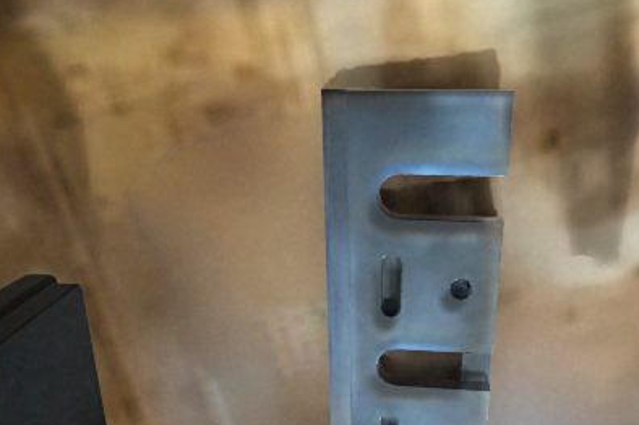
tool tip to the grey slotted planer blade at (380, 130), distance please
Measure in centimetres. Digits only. 3.2
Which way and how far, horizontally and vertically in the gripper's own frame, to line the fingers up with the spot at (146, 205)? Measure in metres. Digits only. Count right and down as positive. -0.035, -0.016
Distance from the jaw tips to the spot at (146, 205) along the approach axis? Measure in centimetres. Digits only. 2.2
